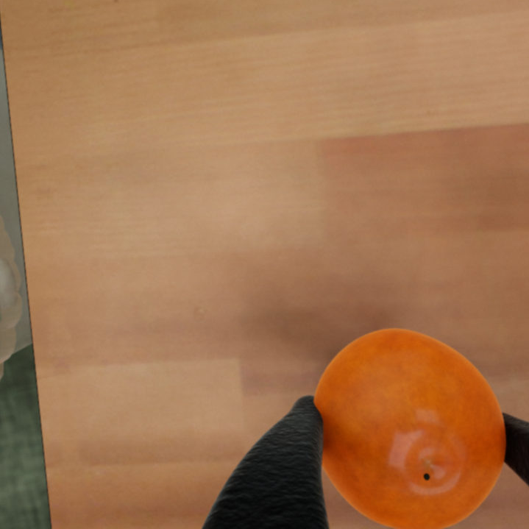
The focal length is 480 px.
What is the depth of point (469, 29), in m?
0.195
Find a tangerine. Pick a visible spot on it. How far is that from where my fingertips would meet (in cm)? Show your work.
Where the fingertips would meet: pixel (394, 409), depth ≈ 15.8 cm
Tangerine: pixel (435, 444), depth ≈ 11.7 cm
Ahead = object depth − fingertip depth = 11.7 − 15.8 = -4.1 cm
Right of the fingertips ≈ 0.0 cm
Down from the fingertips ≈ -0.5 cm
Straight-line distance = √(ahead² + right² + down²) = √((-4.1)² + 0.0² + (-0.5)²) = 4.1 cm
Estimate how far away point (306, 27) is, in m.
0.199
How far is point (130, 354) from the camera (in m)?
0.206
